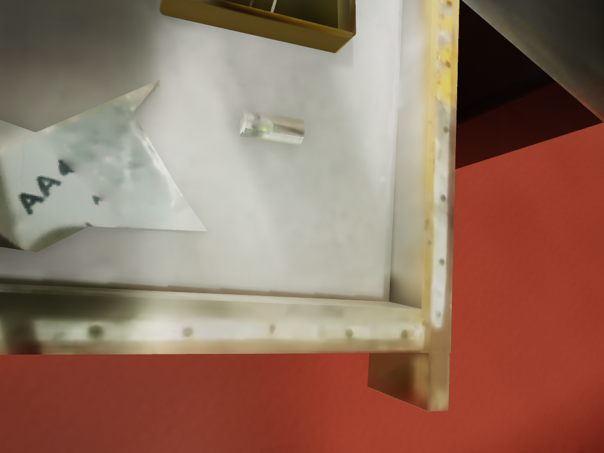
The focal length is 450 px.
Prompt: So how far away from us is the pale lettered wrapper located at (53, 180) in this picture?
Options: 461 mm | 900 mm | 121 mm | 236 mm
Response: 236 mm

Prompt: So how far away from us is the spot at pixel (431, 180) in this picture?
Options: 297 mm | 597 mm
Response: 297 mm

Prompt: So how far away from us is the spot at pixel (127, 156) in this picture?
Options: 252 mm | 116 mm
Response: 252 mm

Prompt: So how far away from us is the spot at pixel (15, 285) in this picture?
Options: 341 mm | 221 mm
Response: 221 mm

